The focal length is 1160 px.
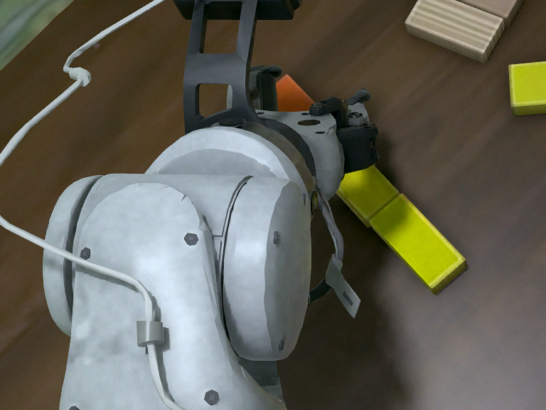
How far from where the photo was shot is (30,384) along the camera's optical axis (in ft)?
2.53

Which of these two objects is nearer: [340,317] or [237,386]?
[237,386]

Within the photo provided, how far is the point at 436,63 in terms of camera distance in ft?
2.57

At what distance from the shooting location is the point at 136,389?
0.42 metres

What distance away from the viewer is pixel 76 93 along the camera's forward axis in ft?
2.77

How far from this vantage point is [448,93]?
2.538ft

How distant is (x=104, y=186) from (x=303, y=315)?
3.96 inches

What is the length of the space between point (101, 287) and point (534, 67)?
1.335 feet

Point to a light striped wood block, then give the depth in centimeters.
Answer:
[453,31], 77.3 centimeters

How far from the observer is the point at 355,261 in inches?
29.42

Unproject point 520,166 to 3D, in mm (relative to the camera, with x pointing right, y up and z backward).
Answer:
(158, 24, -743)

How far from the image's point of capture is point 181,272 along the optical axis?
0.43 meters

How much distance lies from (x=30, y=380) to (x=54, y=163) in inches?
6.17

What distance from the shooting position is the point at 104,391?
0.43m

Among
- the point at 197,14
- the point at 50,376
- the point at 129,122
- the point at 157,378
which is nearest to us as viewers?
the point at 157,378

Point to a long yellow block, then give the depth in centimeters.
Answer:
(405,221), 73.3 centimeters

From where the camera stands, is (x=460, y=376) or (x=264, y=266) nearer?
(x=264, y=266)

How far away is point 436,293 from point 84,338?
0.34 m

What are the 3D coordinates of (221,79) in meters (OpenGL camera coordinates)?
(-0.026, 0.062, -0.575)
